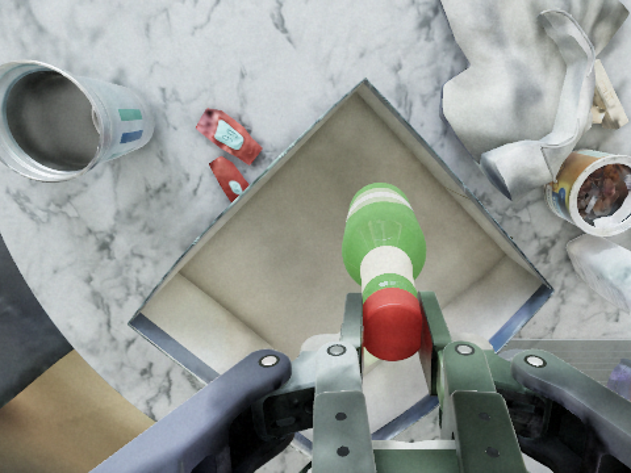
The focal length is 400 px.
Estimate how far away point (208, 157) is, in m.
0.444
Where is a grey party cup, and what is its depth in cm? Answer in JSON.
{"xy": [32, 135], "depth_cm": 34.9}
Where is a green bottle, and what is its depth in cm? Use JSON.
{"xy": [376, 230], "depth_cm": 20.7}
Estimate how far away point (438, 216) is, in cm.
47.0
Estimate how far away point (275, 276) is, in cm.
47.8
